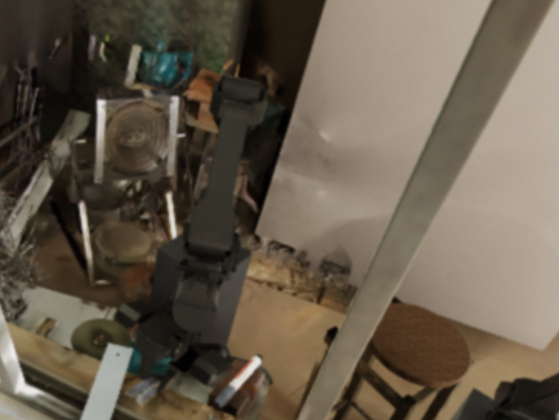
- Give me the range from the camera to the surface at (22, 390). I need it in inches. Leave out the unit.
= 31.9
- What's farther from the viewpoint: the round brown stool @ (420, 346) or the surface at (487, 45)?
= round brown stool @ (420, 346)
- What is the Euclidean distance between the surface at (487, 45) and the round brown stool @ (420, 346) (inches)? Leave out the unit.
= 46.5
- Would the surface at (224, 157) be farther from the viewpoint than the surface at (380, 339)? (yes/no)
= no
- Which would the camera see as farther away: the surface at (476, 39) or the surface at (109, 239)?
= surface at (109, 239)
